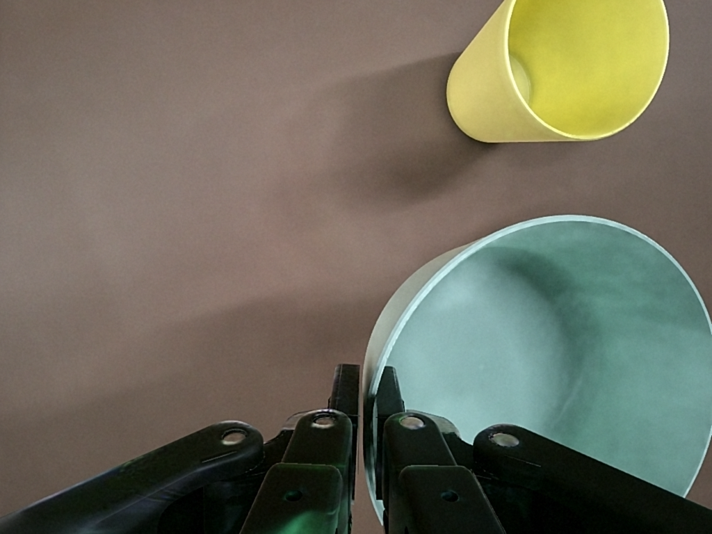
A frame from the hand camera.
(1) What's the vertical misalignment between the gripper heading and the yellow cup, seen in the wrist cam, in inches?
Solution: 5.3 inches up
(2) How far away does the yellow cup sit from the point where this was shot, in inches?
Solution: about 9.1 inches
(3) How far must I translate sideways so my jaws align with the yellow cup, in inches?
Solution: 4.3 inches right
